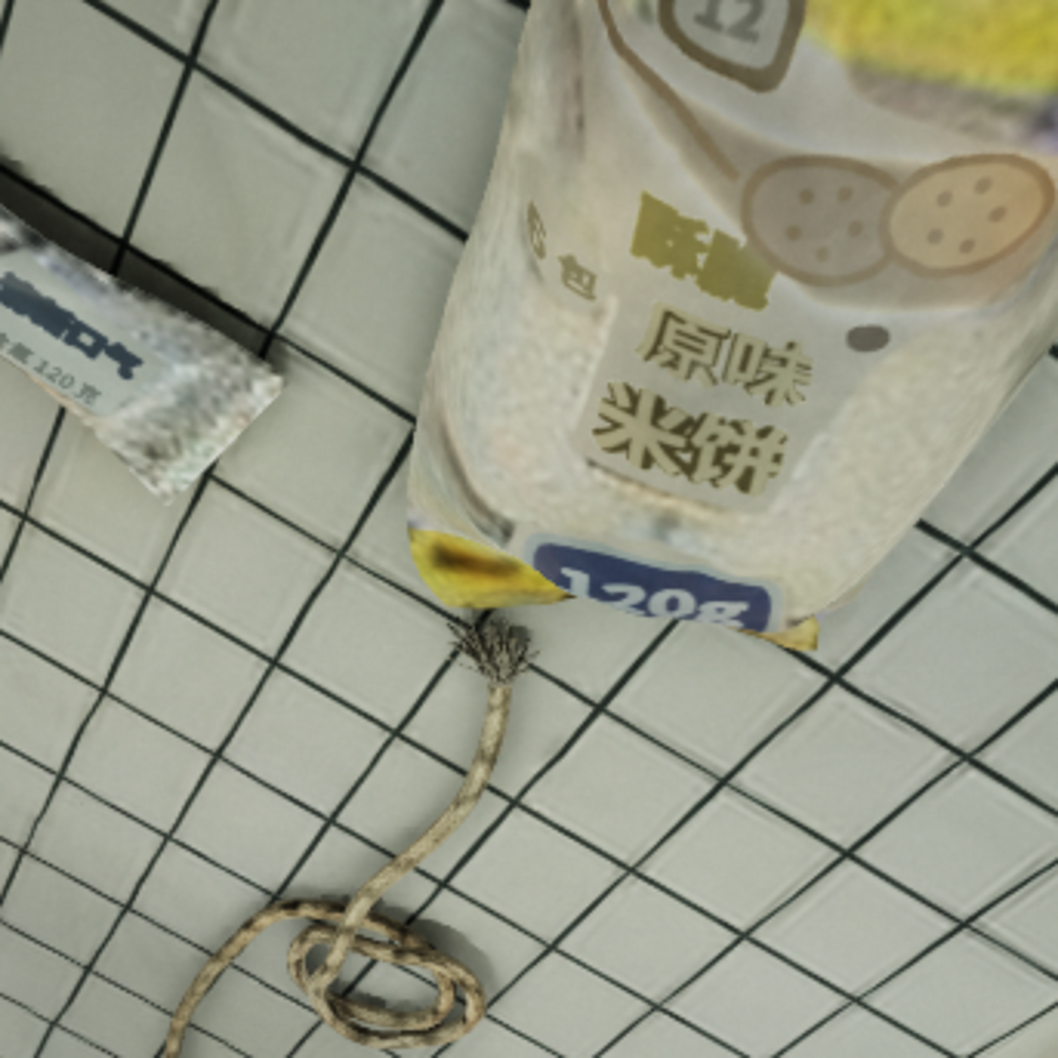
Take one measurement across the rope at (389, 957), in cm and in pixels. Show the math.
True size ≈ 6.8 cm
Edges: (305, 897), (477, 1021)
Apparent size = sqrt((477 - 305)^2 + (1021 - 897)^2) = 212 px
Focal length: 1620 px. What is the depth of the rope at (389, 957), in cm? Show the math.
Distance = focal length * true size / apparent size = 1620 * 6.8 / 212 = 52.0 cm
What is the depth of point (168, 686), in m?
0.46
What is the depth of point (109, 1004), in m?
0.60
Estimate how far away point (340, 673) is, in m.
0.44
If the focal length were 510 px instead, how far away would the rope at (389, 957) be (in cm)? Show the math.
Distance = focal length * true size / apparent size = 510 * 6.8 / 212 = 16.4 cm
